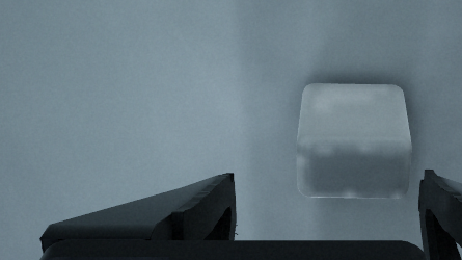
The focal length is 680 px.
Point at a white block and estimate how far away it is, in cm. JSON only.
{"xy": [352, 126], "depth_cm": 20.7}
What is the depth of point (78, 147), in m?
0.252
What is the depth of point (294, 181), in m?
0.257
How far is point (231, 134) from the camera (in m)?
0.248
